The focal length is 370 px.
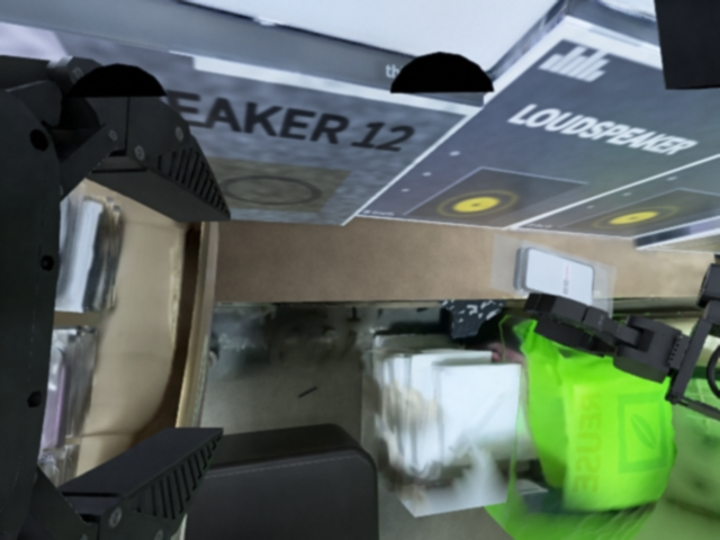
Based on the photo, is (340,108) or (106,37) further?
(340,108)

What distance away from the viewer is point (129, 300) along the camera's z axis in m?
0.42

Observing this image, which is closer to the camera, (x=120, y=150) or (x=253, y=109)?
(x=120, y=150)

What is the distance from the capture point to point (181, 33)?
0.20 meters

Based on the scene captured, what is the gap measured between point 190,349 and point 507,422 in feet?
3.02

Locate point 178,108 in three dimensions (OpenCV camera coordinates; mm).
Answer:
(-120, -107, 248)

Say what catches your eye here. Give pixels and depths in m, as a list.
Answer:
- grey phone case packet (506,246): 0.674 m

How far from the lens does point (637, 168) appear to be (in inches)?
16.21

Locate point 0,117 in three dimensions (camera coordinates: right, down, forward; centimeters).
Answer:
(-5.9, -2.5, 6.1)

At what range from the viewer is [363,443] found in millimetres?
1120

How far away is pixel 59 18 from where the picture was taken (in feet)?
0.59

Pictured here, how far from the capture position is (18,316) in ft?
0.21

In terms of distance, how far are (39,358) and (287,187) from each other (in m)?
0.35

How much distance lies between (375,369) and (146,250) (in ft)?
2.50

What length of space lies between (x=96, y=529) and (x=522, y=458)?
40.27 inches

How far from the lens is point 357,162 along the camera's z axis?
34.3 cm

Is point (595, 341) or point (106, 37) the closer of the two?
point (106, 37)

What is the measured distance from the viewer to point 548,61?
0.24 metres
